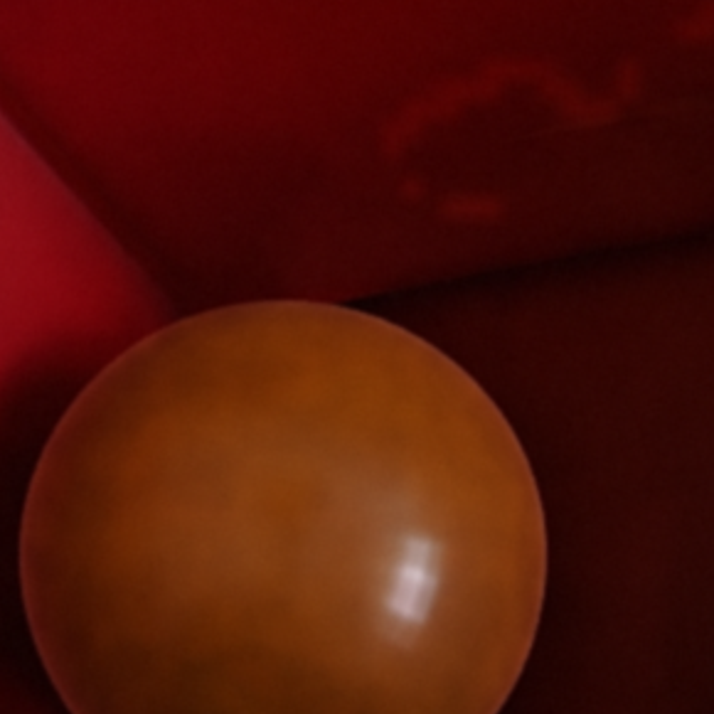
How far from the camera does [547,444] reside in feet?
0.328

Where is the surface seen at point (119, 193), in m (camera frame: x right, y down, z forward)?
(-0.035, -0.025, 0.093)

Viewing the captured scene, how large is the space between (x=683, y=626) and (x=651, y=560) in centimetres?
1.1

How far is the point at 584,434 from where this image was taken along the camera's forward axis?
9.9cm

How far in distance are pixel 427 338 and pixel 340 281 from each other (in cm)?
1.8

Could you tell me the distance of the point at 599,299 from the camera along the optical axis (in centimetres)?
10.9

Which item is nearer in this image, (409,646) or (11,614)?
(409,646)

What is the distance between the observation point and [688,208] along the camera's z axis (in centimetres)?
10.2

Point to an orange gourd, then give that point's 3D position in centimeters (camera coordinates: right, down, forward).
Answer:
[193, 545], at (-1.1, 1.2, 4.1)

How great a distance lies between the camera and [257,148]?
8.7 centimetres

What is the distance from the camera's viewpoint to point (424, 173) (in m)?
0.094

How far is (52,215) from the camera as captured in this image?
0.084 m

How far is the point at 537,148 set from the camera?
9.0 cm

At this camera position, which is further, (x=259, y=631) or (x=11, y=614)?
(x=11, y=614)

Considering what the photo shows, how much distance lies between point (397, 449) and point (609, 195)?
0.073 metres

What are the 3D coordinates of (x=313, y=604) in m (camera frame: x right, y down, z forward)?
(-0.003, 0.016, 0.040)
